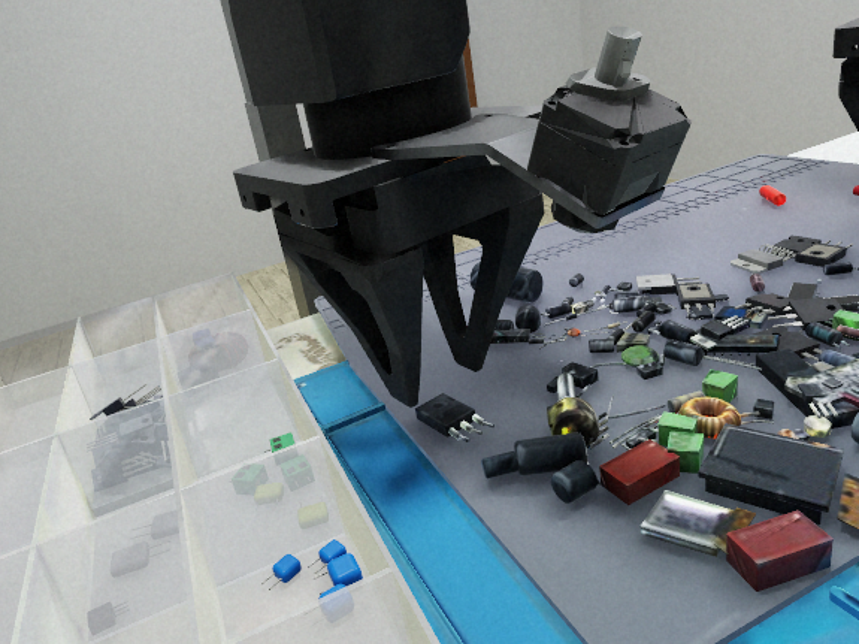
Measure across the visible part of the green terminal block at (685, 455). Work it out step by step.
Physical size ≈ 1.4 cm
Edges: (685, 431), (685, 472)
Apparent size = 472 - 431 = 41 px
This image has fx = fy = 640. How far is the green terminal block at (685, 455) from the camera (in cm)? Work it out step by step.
Depth = focal length · physical size / apparent size = 640 · 1.4 / 41 = 21.9 cm
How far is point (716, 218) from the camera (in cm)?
43.0
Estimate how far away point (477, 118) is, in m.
0.210
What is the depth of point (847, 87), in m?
0.315
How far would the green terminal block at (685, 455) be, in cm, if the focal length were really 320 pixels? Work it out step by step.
Depth = focal length · physical size / apparent size = 320 · 1.4 / 41 = 10.9 cm
